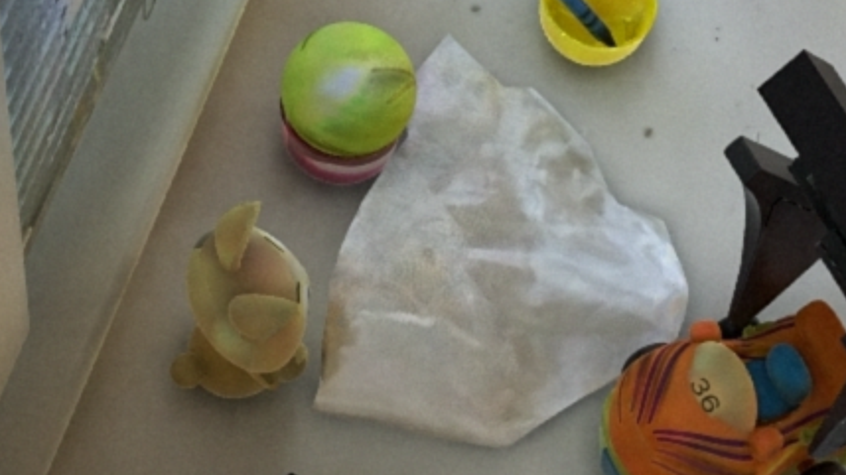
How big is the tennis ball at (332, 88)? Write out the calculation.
Actual size ≈ 6.1 cm
Opposite edges: (280, 88), (415, 88)
Size in the image = 415 − 280 = 135 px
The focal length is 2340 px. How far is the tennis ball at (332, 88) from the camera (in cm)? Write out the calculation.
Depth = focal length × actual size / size in the image = 2340 × 6.1 / 135 = 105.7 cm
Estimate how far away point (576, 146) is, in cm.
114.7
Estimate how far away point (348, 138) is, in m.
1.054
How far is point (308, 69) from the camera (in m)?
1.049
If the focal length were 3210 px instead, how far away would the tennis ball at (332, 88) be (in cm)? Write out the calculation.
Depth = focal length × actual size / size in the image = 3210 × 6.1 / 135 = 145.0 cm
